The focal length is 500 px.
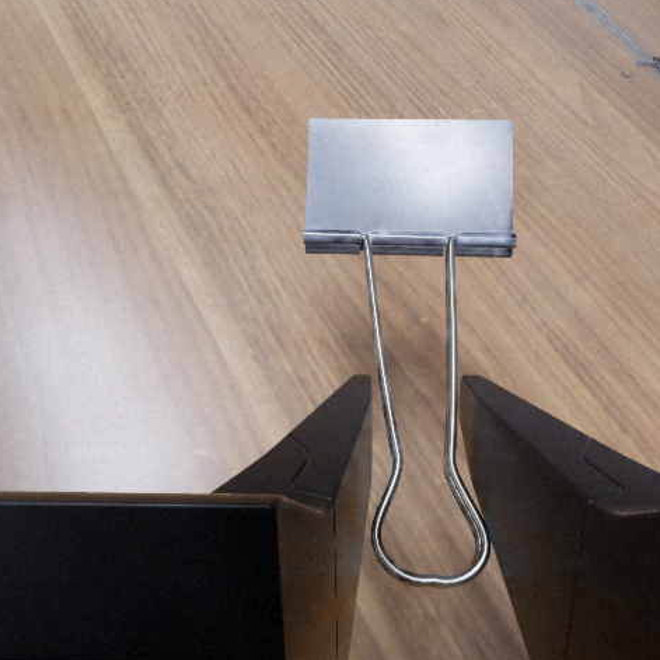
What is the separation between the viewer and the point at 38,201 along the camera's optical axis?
0.198 m

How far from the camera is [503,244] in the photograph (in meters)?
0.113

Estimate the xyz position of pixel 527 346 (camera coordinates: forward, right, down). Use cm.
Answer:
(21.2, 8.6, 0.3)

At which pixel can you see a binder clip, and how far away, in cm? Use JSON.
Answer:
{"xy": [393, 205], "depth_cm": 11.7}

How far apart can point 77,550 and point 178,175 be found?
0.661 feet

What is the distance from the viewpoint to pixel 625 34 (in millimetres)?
330

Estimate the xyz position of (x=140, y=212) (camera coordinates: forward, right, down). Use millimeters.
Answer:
(204, -77, -53)

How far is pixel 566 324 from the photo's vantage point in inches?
8.66

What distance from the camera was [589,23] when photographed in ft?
1.073

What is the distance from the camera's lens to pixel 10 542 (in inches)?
1.56

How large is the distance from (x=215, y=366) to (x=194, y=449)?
2.9cm

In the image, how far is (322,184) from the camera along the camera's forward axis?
0.119 metres

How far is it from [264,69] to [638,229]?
218mm

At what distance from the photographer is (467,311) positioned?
21.3 cm
